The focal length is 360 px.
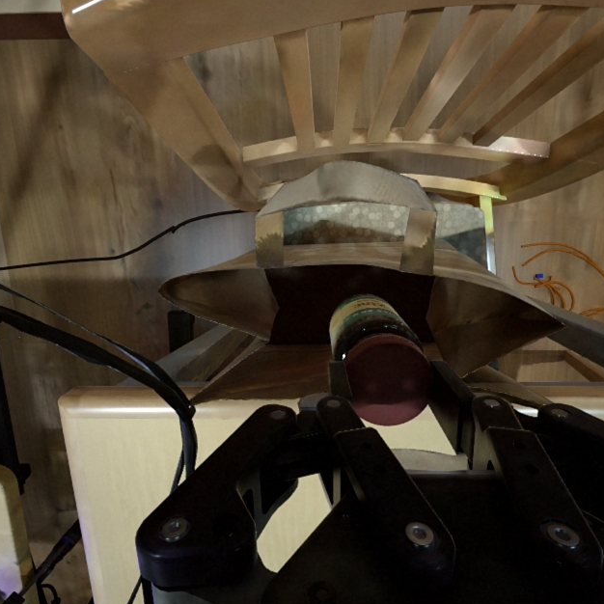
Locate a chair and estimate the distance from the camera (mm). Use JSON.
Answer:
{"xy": [128, 22], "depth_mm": 201}

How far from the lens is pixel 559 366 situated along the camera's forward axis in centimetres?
110.5

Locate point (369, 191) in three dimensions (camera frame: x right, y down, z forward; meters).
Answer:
(0.036, -0.059, 0.195)

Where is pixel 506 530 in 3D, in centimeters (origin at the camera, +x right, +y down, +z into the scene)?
(4.2, 4.7, 7.5)

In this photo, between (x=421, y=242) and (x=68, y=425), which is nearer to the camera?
(x=421, y=242)

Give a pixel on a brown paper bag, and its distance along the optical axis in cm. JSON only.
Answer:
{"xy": [260, 284], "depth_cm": 48.7}

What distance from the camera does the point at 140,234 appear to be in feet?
3.561

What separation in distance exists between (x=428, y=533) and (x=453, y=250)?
0.497 meters

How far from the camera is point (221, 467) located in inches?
3.63

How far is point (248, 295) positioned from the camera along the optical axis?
1.349 feet

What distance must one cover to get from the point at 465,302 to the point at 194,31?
33.0cm

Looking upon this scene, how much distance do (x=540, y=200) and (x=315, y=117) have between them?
2.182 ft

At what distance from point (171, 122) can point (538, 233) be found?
1.061 metres

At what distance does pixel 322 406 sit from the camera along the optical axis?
0.393ft

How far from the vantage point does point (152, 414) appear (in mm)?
351

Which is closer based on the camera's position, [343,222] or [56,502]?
[343,222]

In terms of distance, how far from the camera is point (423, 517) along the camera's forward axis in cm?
7.1

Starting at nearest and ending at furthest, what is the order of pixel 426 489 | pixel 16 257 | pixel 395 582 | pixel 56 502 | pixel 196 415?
pixel 395 582
pixel 426 489
pixel 196 415
pixel 16 257
pixel 56 502

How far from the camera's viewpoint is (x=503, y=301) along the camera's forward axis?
326 millimetres

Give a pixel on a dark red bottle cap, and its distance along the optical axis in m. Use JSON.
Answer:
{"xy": [395, 389], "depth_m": 0.159}
